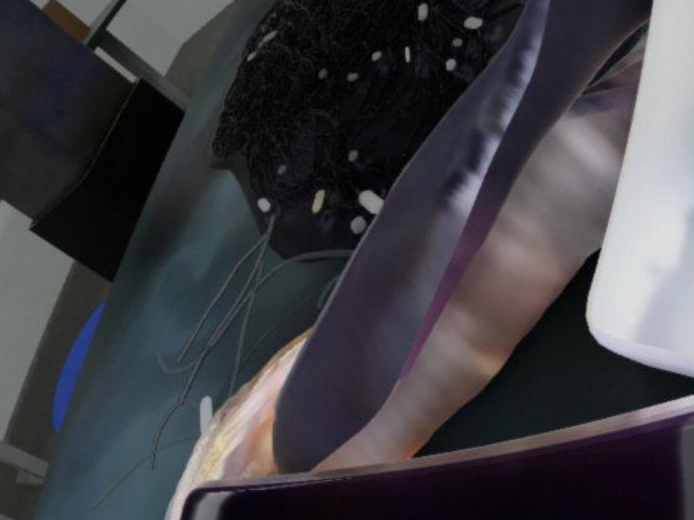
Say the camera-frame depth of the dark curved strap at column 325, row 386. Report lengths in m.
~0.158 m.

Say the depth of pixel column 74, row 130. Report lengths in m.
~0.564 m.

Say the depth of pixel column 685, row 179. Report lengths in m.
~0.111 m.

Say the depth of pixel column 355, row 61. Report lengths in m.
~0.298 m.

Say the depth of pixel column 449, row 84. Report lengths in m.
~0.242 m.

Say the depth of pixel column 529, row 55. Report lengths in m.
~0.124 m.

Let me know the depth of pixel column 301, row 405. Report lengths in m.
~0.164 m.

